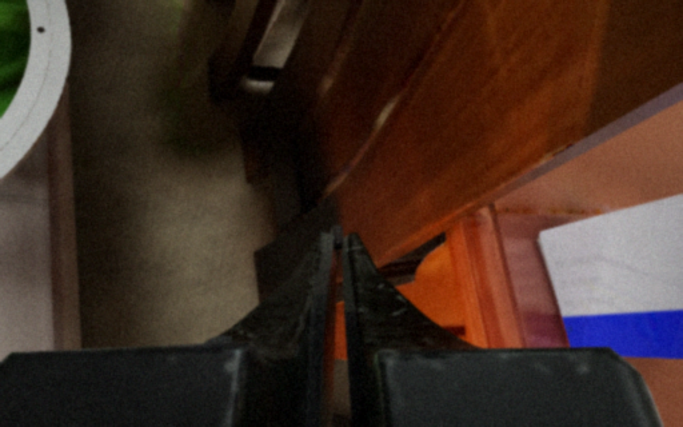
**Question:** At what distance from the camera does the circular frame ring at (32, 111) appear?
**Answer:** 36.3 cm

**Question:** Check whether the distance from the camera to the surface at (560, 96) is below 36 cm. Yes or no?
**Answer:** yes

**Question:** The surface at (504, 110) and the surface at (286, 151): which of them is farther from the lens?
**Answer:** the surface at (286, 151)

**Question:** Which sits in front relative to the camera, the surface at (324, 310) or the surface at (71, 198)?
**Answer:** the surface at (324, 310)

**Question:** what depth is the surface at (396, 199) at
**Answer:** 38.4 cm

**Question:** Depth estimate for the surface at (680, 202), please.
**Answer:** 22.6 cm

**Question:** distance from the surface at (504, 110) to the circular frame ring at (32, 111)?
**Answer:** 34.4 cm

